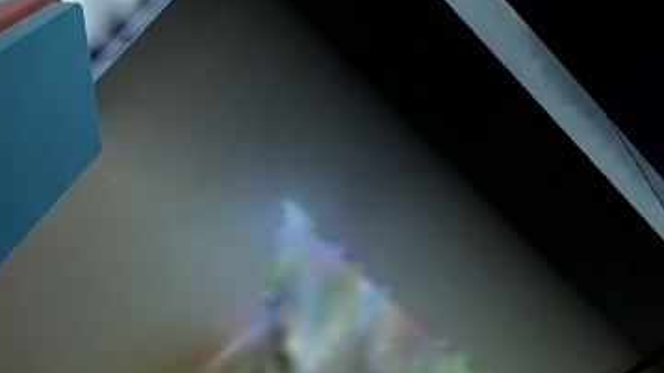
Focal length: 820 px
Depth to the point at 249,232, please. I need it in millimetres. It's roughly 671 millimetres from the lens.
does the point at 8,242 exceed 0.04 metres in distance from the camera Yes
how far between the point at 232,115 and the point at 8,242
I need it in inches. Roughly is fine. My estimate is 21 inches.
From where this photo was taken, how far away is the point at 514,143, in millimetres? 619 millimetres from the camera.
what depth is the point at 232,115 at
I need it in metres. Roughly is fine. That's 0.63 metres.
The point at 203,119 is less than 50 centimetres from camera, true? No
